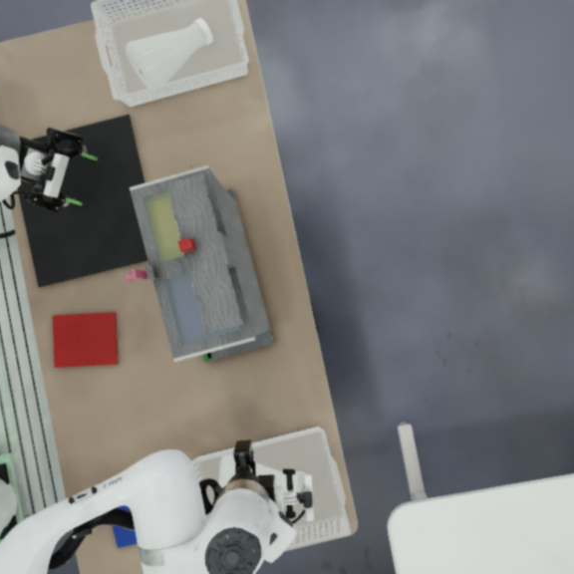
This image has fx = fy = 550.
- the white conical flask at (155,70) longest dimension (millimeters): 157
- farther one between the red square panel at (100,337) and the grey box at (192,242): red square panel
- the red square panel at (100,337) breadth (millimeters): 137
